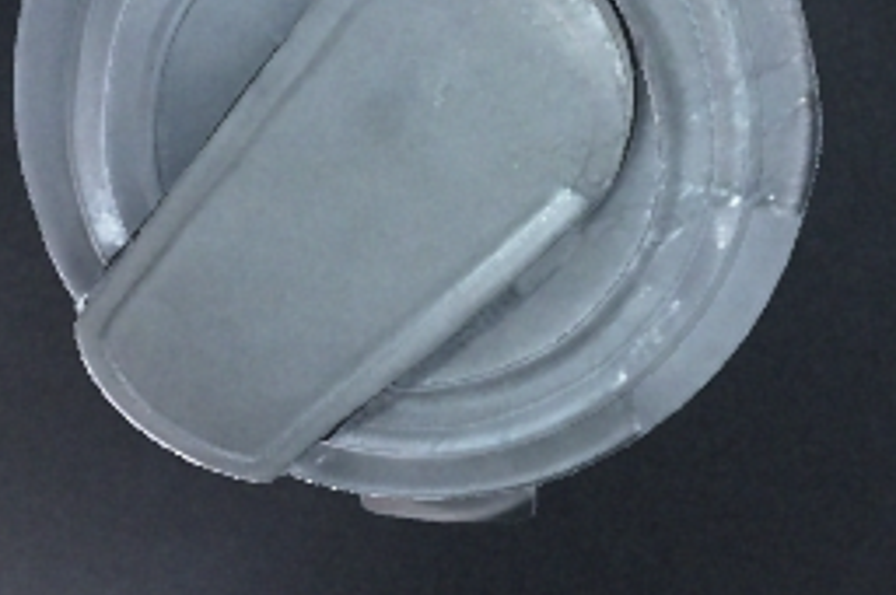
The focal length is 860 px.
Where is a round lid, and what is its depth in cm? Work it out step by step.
Location: (488, 113)
Edges: (14, 96), (818, 96)
Size in pixels = 818 − 14 = 804 px
Actual size ≈ 8.5 cm
Depth = focal length × actual size / size in pixels = 860 × 8.5 / 804 = 9.1 cm
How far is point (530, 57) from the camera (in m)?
0.082
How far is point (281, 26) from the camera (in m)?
0.088
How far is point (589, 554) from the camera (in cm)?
38.1
